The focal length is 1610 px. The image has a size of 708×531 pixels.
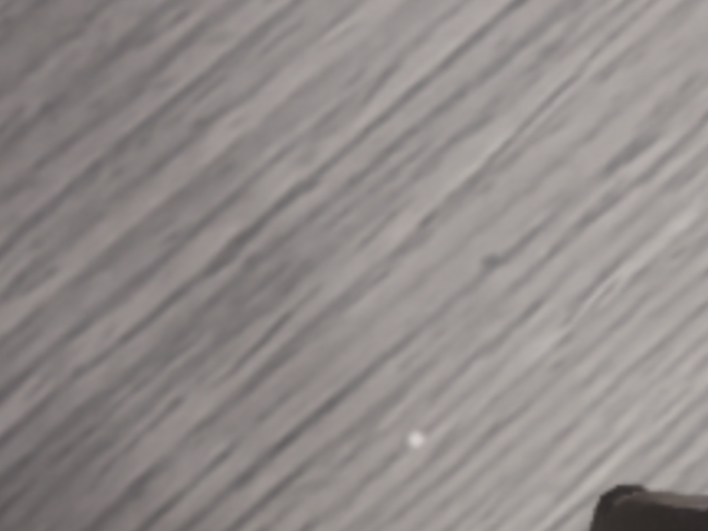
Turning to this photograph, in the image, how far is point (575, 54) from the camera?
0.16 metres

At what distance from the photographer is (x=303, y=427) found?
0.15 m

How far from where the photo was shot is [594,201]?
0.16 metres

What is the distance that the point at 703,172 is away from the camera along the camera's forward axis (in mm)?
159

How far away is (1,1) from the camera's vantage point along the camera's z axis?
149 millimetres

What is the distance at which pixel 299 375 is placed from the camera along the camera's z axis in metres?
0.15

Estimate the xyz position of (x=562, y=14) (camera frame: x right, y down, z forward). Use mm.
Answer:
(20, -24, 157)

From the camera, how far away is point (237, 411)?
151mm

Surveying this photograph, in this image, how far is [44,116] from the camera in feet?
0.49

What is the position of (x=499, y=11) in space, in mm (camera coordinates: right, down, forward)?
(14, -24, 156)

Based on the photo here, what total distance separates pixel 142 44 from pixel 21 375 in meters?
0.03

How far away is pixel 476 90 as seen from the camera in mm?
156

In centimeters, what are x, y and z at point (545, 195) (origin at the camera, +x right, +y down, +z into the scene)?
(1.8, -0.7, 15.6)
